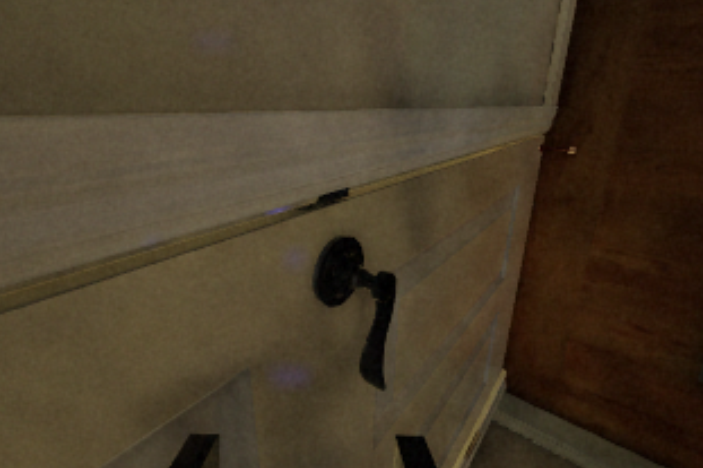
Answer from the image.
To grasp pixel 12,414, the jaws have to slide left.
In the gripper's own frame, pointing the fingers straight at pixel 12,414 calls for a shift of 12.9 cm to the left and 1.8 cm down.
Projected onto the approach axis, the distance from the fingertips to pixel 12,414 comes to 5.6 cm.
